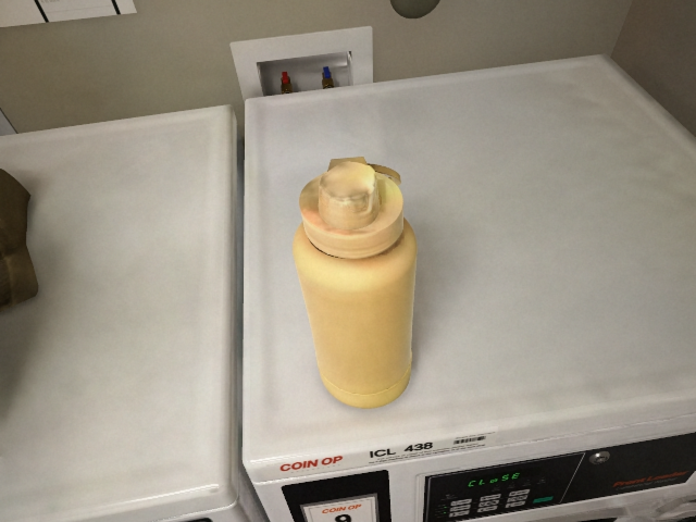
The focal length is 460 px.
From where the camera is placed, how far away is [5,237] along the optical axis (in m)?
0.615

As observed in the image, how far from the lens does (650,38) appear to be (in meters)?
0.902

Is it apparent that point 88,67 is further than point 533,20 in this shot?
No

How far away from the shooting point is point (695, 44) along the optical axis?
0.806m

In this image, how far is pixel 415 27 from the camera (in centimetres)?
91.0

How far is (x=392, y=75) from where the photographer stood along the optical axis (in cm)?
97.9

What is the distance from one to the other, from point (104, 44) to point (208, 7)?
20.5 cm

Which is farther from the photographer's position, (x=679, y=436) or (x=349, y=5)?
(x=349, y=5)

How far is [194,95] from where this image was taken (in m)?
0.947

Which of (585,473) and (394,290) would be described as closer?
(394,290)

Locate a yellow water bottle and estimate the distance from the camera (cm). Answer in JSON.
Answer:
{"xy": [369, 339], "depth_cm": 35.8}

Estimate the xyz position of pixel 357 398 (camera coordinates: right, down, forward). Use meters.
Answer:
(0.009, 0.130, 0.436)

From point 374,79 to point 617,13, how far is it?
513 mm

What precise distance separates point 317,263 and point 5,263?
0.516 metres

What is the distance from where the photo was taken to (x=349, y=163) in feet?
0.948

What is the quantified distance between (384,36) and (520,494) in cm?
81.9

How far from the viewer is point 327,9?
86.0 centimetres

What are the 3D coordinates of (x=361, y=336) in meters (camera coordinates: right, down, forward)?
(0.010, 0.058, 0.353)
